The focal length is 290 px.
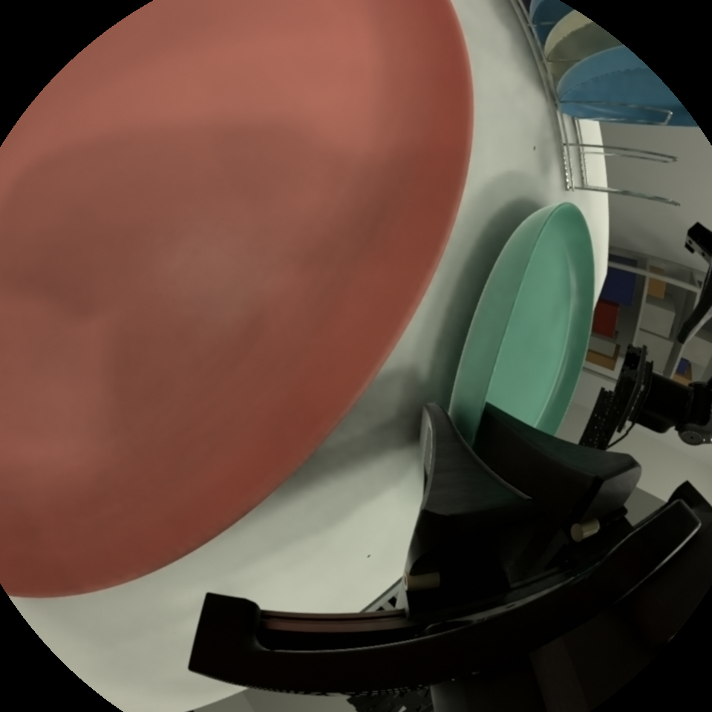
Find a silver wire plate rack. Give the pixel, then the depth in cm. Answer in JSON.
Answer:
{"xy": [563, 145], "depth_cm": 13.4}

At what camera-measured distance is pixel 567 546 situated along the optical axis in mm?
45

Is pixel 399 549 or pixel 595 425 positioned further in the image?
pixel 595 425

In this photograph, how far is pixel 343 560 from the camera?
113 millimetres

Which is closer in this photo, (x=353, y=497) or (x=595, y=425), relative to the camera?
(x=353, y=497)

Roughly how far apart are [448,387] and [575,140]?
293 millimetres

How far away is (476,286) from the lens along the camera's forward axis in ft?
0.355

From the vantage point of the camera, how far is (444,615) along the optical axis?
0.129ft

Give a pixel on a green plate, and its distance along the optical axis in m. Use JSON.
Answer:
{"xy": [543, 312], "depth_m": 0.152}

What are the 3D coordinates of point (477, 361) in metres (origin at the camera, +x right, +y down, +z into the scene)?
(0.041, 0.002, 0.091)

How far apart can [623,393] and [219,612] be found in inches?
21.39

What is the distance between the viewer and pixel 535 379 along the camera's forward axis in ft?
0.572

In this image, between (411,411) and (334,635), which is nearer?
(334,635)

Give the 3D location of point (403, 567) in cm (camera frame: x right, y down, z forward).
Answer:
(3.4, 15.2, 16.6)

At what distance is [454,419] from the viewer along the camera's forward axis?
4.01 inches

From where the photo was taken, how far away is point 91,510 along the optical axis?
3.4cm

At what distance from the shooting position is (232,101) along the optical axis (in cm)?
3.5

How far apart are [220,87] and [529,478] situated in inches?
4.55

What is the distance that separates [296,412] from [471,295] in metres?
0.088
